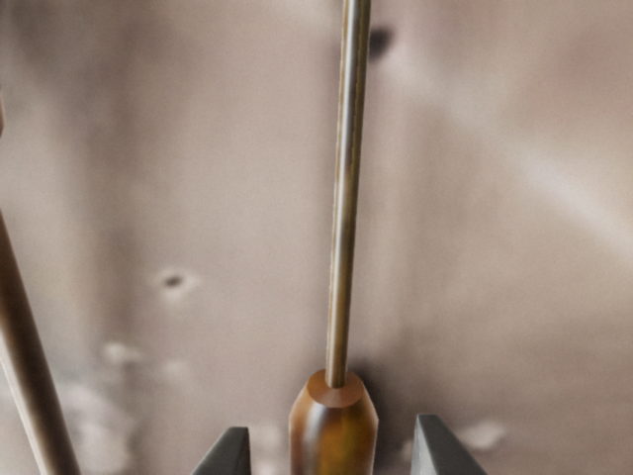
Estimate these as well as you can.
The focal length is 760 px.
Taking depth into account, what's the distance between the spot at pixel column 632, row 421 and the spot at pixel column 502, row 332 in inches? No need to be exact. Format: JSON
=> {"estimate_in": 1}
Depth reading at the small yellow screwdriver at pixel column 329, row 447 in inches? No need to be exact. Format: JSON
=> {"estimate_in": 4}
Quick one: the spot at pixel column 632, row 421 nearer the lens than the spot at pixel column 446, row 109? Format: JSON
=> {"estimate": false}
